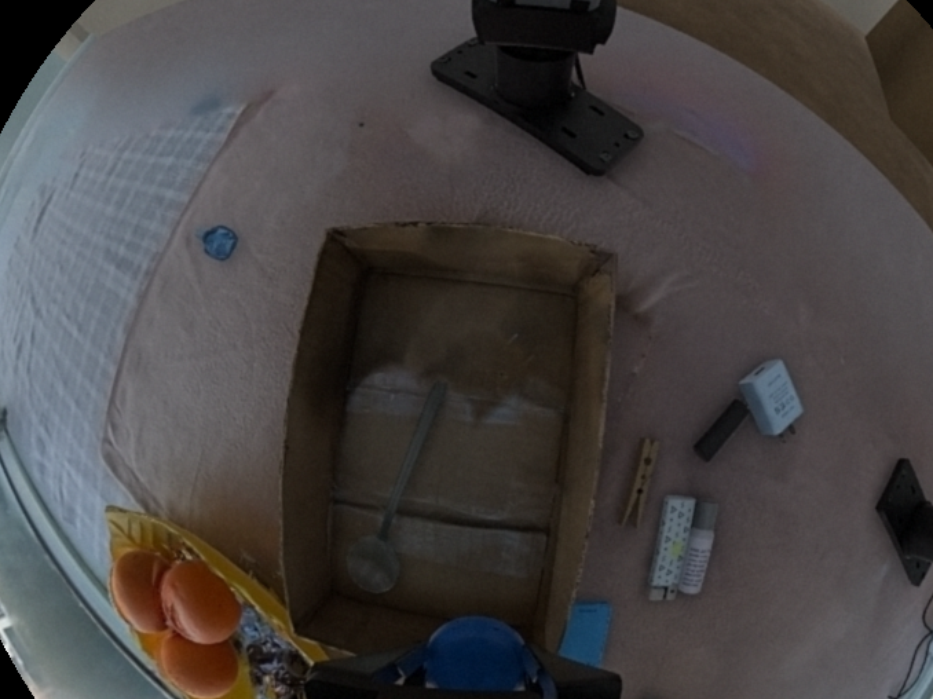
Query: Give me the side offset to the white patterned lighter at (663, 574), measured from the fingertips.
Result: 13.2 centimeters to the right
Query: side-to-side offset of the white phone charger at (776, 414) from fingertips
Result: 21.8 centimeters to the right
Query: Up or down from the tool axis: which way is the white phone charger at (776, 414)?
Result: up
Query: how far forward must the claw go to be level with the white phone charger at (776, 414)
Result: 6.8 centimeters
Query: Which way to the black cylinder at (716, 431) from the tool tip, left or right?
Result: right
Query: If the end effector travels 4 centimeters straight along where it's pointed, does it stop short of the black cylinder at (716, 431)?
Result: yes
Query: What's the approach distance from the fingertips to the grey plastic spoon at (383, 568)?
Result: 9.9 centimeters
